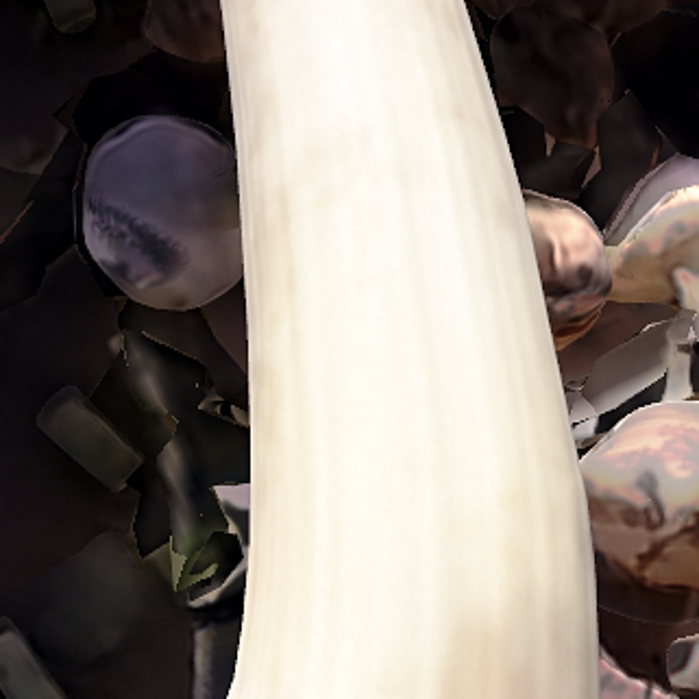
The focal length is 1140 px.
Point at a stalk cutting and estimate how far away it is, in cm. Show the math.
Position in the image: (103, 462)
Endpoints: (50, 399), (128, 477)
Size in the image = sqrt((128 - 50)**2 + (477 - 399)**2) = 110 px
Real size ~ 3.4 cm
Distance from the camera = focal length * real size / size in the image = 1140 * 3.4 / 110 = 35.2 cm
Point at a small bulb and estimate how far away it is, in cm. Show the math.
Position in the image: (188, 223)
Endpoints: (163, 115), (163, 309)
Size in the image = 309 - 115 = 194 px
Real size ~ 5.8 cm
Distance from the camera = focal length * real size / size in the image = 1140 * 5.8 / 194 = 34.1 cm
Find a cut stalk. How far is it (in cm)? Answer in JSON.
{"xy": [5, 656], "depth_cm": 33.8}
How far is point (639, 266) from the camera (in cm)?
33.0
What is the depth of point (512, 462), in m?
0.073
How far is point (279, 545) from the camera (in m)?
0.075
